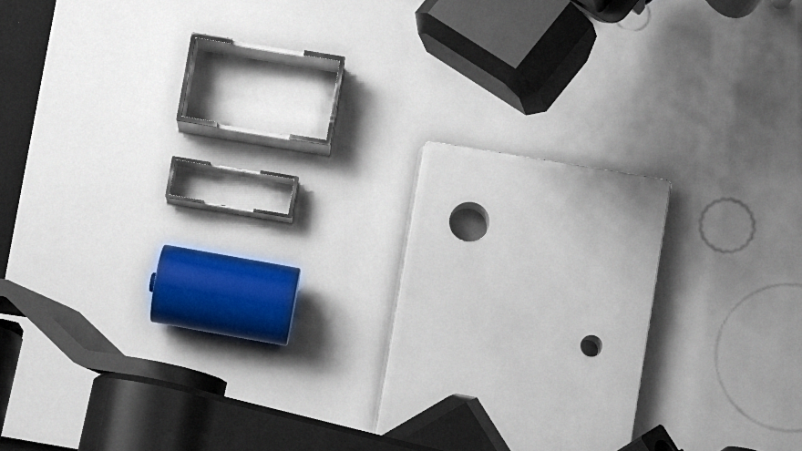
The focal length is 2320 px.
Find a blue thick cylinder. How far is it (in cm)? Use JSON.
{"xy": [214, 280], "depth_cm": 95.6}
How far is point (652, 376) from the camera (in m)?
0.980
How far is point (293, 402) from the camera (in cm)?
98.3
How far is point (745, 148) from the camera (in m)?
0.989
